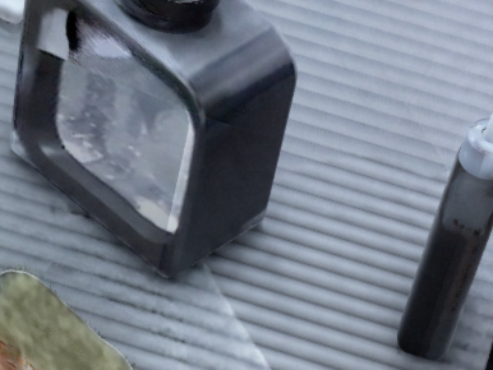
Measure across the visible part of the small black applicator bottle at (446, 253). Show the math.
True size ≈ 2.3 cm
Edges: (424, 246), (478, 265)
Size in the image = √((478 - 424)² + (265 - 246)²) = 57 px
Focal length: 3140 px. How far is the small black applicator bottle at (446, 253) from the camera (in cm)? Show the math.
Distance from the camera = focal length · true size / size in the image = 3140 · 2.3 / 57 = 126.7 cm
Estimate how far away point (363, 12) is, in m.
1.444
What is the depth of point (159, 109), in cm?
125.0
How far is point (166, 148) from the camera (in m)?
1.257
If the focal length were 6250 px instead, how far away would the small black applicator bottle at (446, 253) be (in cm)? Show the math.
Distance from the camera = focal length · true size / size in the image = 6250 · 2.3 / 57 = 252.2 cm
